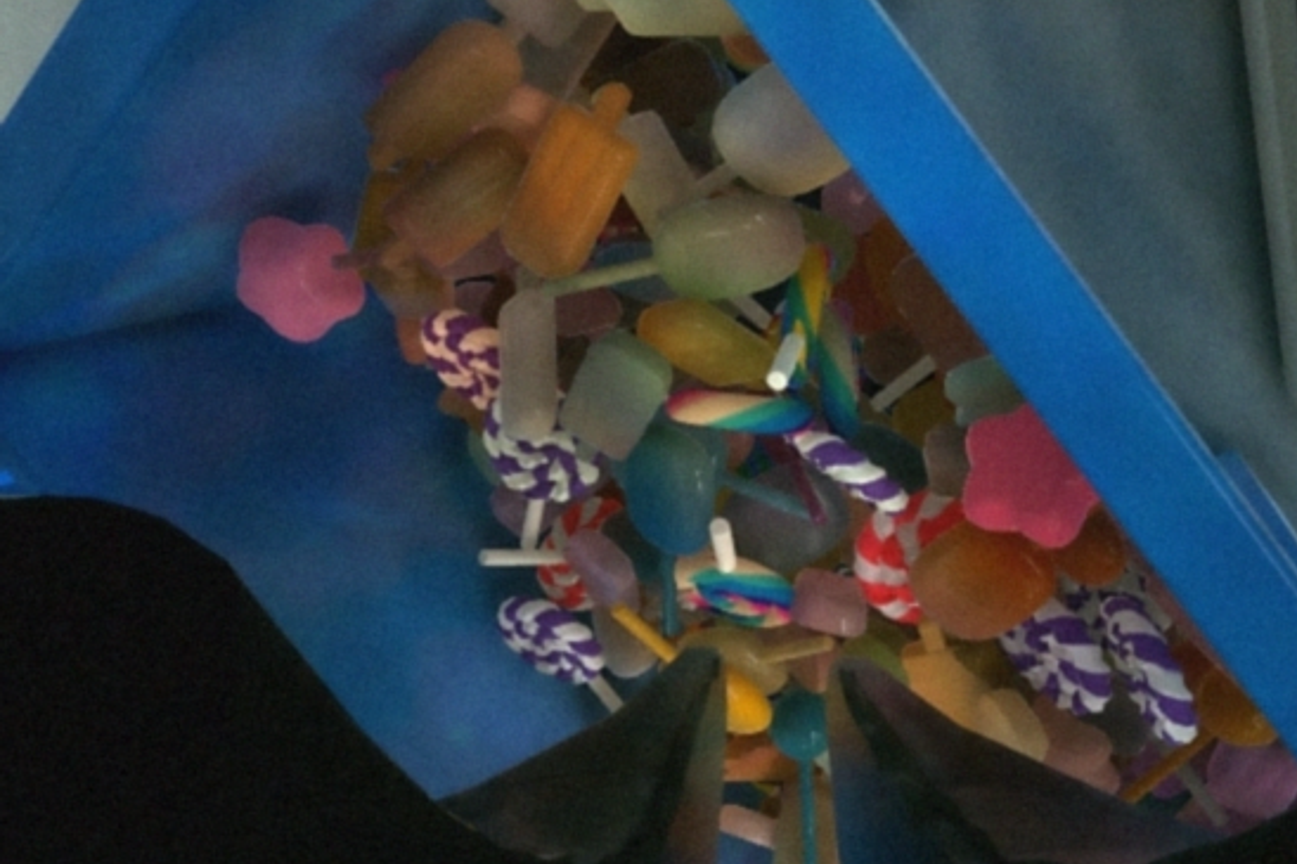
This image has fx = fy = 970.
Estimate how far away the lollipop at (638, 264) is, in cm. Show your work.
Physical size ≈ 4.2 cm
Edges: (542, 284), (801, 232)
Size in the image = √((801 - 542)² + (284 - 232)²) = 264 px
Distance from the camera = focal length · physical size / size in the image = 970 · 4.2 / 264 = 15.4 cm
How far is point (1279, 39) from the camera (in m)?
0.160
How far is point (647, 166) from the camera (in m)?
0.170
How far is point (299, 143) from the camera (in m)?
0.163
